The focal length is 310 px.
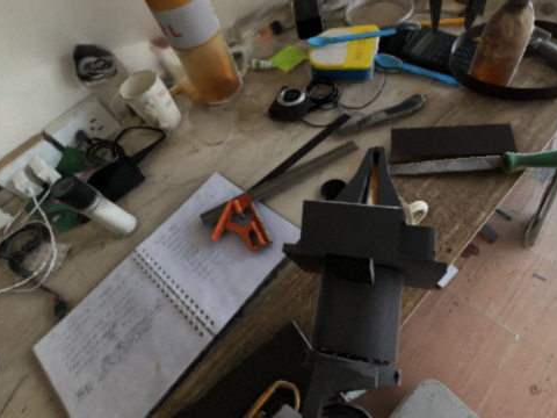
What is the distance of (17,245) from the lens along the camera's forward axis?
0.657 meters

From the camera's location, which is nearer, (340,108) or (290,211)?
(290,211)

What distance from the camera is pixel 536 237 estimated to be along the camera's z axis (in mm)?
1122

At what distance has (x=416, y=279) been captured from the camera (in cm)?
20.3

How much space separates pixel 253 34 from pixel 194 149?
39.4 centimetres

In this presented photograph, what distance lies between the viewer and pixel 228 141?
649mm

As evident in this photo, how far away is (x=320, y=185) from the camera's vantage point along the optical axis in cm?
52.9

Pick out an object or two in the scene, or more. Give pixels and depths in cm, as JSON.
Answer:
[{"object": "curved black strip", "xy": [479, 86], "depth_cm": 50.2}, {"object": "brownish bottle", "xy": [518, 26], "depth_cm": 41.6}, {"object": "wall socket box", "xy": [92, 120], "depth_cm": 72.1}, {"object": "black sanding block", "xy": [422, 144], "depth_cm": 47.5}]

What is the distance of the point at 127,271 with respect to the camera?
1.758ft

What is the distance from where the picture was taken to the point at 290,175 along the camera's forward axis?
0.545m

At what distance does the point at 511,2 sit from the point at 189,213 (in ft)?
1.939

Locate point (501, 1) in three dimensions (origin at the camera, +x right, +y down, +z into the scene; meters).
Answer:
(0.444, -0.412, 0.575)

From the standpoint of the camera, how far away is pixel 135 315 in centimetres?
49.2

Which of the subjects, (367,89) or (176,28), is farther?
(367,89)

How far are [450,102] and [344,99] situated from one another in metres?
0.200

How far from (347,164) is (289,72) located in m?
0.306

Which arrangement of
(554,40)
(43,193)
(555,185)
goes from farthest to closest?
(555,185) > (43,193) > (554,40)

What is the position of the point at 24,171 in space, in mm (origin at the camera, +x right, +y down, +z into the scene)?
(-510, -77, 691)
